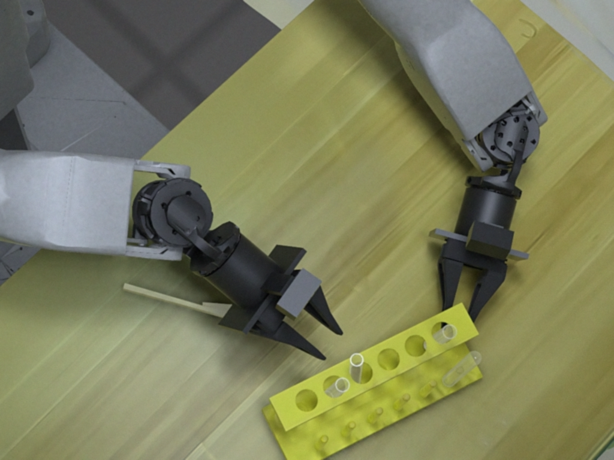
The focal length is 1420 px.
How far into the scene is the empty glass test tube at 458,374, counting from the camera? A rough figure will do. It's 1.5m away.
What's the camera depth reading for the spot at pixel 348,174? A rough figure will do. Somewhere near 1.6m.
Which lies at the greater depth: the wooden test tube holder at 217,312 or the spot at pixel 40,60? the spot at pixel 40,60
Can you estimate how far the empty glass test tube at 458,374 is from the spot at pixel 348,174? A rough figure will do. The distance is about 0.3m.
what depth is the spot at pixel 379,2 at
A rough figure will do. Looks like 1.4m.
